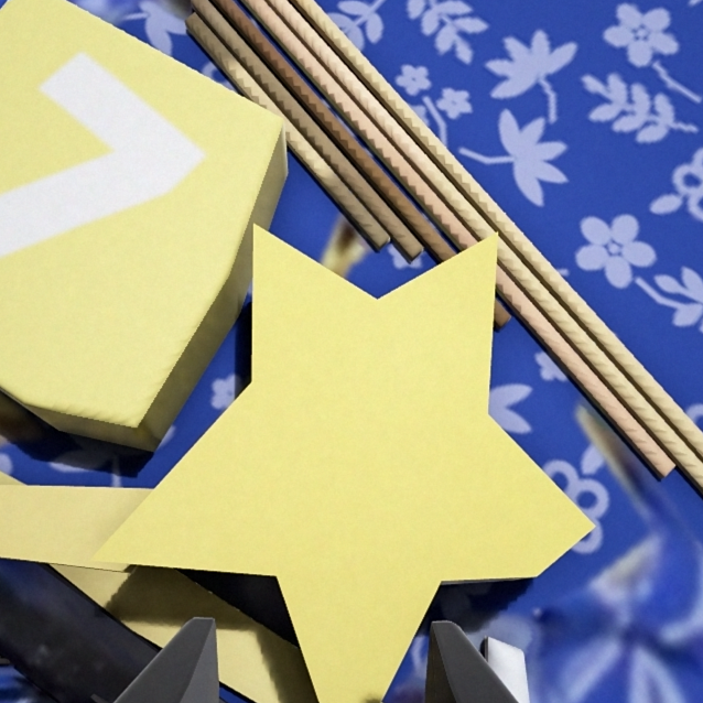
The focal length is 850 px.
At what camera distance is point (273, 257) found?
15.7 cm

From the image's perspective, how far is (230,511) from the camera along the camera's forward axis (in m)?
0.141

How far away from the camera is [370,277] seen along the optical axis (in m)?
0.188

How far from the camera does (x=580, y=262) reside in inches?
7.48

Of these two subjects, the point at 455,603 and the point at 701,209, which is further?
the point at 701,209

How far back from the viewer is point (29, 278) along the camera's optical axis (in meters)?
0.162

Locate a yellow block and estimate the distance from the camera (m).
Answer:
(123, 206), 0.166 m

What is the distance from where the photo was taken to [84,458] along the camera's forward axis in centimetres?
17.6

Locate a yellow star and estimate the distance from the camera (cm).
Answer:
[378, 401], 14.8 cm

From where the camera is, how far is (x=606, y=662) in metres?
0.166

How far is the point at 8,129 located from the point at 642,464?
14.6cm

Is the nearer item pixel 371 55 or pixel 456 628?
pixel 456 628

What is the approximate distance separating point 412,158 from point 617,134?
0.049 metres

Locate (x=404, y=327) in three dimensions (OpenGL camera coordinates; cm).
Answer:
(0.9, 0.4, -15.2)

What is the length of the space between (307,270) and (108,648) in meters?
0.079

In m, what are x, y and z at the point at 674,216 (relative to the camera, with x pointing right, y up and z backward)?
(0.074, 0.031, -0.194)

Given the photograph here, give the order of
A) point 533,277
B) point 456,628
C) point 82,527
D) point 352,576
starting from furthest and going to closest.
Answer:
point 533,277 > point 82,527 > point 352,576 > point 456,628

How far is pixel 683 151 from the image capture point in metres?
0.199

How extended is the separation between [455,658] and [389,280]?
0.351ft
